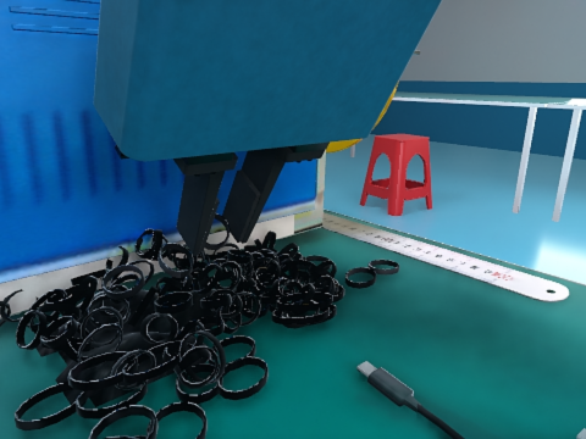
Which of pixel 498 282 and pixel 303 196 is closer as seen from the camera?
pixel 498 282

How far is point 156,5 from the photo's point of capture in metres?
0.136

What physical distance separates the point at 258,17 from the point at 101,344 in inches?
6.86

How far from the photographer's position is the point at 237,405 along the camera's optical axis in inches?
7.93

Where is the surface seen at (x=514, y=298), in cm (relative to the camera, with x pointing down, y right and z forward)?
(5.2, 14.7, 30.8)

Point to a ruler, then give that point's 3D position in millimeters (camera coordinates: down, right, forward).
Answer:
[465,264], at (35, 134, 357)

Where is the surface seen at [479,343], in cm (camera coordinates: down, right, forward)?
(6.8, 10.3, 25.5)

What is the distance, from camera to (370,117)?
0.793 feet

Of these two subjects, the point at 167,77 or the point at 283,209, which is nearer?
the point at 167,77

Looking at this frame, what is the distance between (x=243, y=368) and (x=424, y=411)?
8.7cm

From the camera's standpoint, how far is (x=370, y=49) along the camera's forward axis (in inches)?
8.00

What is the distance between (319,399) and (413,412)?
0.135 feet

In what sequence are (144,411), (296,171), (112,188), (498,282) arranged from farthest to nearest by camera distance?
(296,171)
(498,282)
(112,188)
(144,411)

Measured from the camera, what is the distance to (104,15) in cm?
16.2

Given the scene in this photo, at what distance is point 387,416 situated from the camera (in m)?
0.198

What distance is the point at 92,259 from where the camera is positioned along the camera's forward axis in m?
0.274

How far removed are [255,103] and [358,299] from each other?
0.164 meters

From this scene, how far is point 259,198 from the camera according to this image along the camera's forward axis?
0.847 ft
